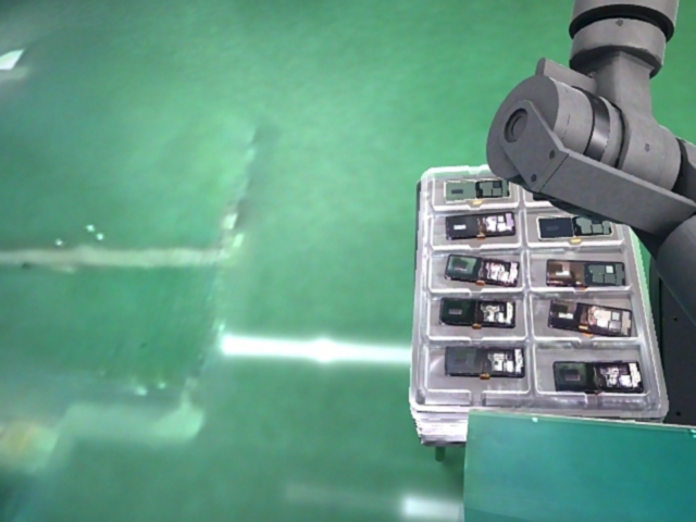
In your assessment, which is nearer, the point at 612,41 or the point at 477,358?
the point at 612,41

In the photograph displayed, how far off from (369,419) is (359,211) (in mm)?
740

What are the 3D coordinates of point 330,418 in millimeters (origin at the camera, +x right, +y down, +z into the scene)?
(-49, 426, 1716)

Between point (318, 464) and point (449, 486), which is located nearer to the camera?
point (449, 486)

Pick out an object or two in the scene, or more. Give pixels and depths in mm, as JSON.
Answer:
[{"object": "tray", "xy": [519, 392], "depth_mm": 976}]

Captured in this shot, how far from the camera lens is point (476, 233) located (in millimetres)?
1177

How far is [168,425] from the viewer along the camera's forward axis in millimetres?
1814

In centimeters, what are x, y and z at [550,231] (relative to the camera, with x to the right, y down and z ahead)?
(36.8, -5.4, 114.8)

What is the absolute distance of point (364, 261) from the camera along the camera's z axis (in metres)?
2.005

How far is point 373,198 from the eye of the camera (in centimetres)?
215.7

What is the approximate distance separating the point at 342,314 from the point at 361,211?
406mm

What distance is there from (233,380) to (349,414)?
0.377 m

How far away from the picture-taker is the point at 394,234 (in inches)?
80.48

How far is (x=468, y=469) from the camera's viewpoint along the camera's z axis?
75.6cm

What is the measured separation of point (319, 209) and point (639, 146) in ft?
5.873

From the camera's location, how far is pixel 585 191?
1.343 ft

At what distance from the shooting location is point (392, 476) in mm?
1585

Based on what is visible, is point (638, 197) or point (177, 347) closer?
point (638, 197)
